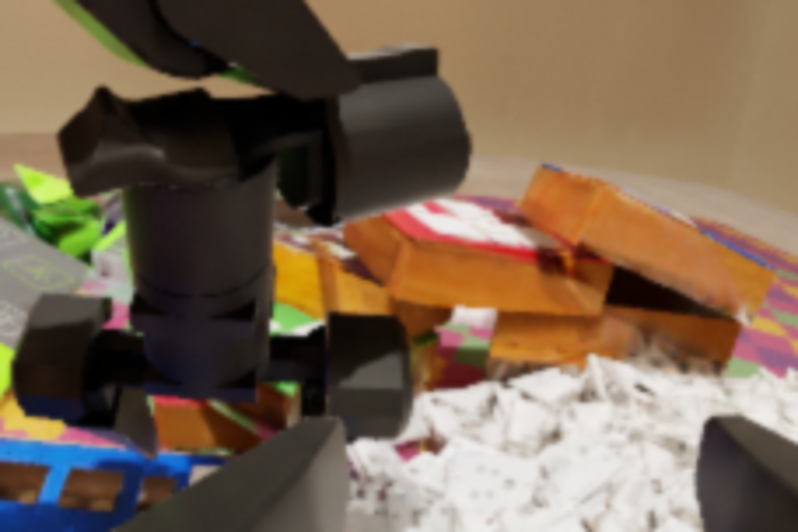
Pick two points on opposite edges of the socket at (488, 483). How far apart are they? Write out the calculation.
True span ≈ 5.5 cm
Edges: (448, 478), (535, 491)
Span in pixels = √((535 − 448)² + (491 − 478)²) = 88 px
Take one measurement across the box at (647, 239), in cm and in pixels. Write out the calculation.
True span ≈ 5.5 cm
Edges: (633, 270), (663, 206)
Span in pixels = √((663 − 633)² + (270 − 206)²) = 71 px
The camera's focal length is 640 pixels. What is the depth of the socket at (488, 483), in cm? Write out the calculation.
Distance = focal length × true span ÷ span in pixels = 640 × 5.5 ÷ 88 = 40.0 cm
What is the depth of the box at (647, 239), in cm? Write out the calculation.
Distance = focal length × true span ÷ span in pixels = 640 × 5.5 ÷ 71 = 49.6 cm
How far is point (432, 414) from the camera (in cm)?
50.5
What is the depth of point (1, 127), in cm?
138.7
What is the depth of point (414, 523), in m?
0.41
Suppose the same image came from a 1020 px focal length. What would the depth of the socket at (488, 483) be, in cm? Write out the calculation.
Distance = focal length × true span ÷ span in pixels = 1020 × 5.5 ÷ 88 = 63.8 cm
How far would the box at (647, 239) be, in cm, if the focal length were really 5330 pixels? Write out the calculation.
Distance = focal length × true span ÷ span in pixels = 5330 × 5.5 ÷ 71 = 412.9 cm
